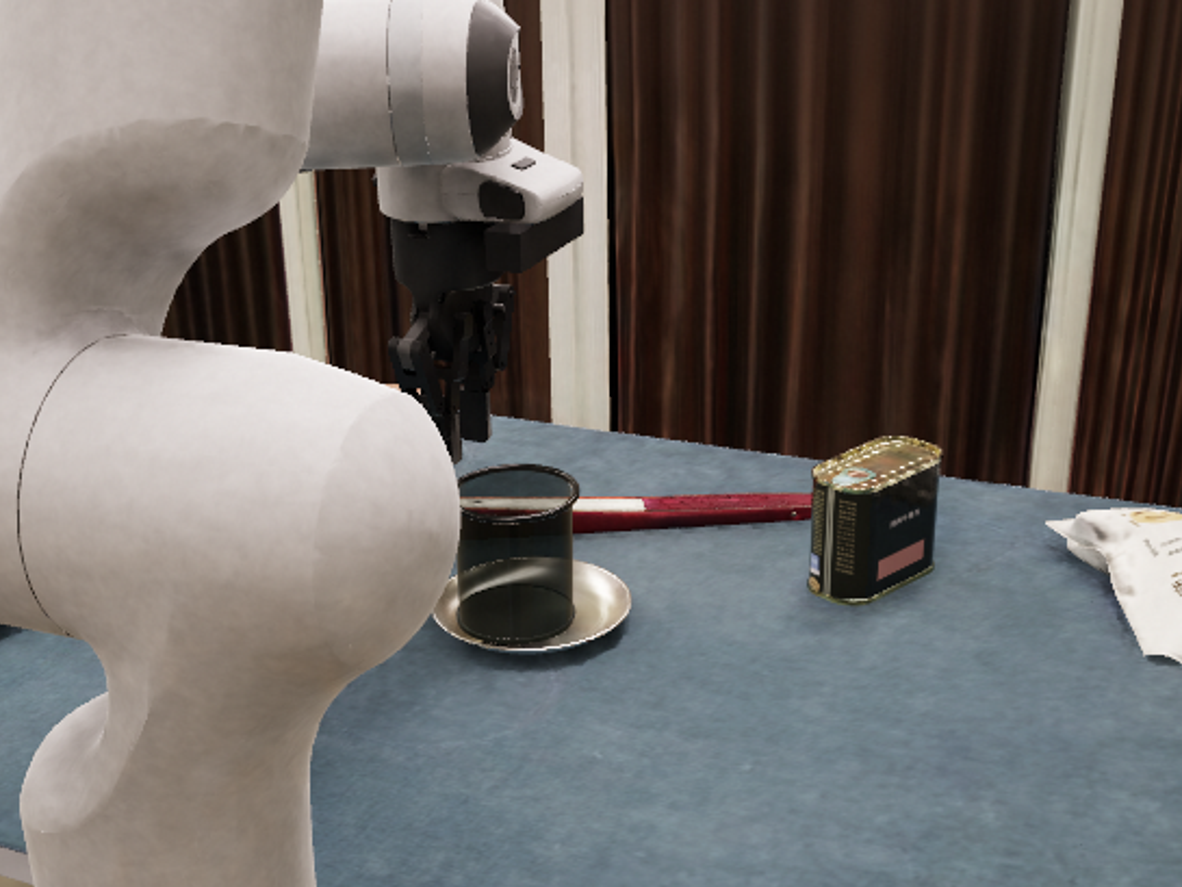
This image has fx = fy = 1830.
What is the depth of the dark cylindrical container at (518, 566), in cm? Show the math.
Actual span ≈ 12.9 cm
Edge pixels: (518, 464), (518, 644)
Span in pixels = 644 - 464 = 180 px
Depth = focal length * actual span / span in pixels = 1830 * 12.9 / 180 = 131.2 cm
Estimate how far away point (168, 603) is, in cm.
59.0
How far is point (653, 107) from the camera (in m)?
1.641
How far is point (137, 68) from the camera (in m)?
0.580
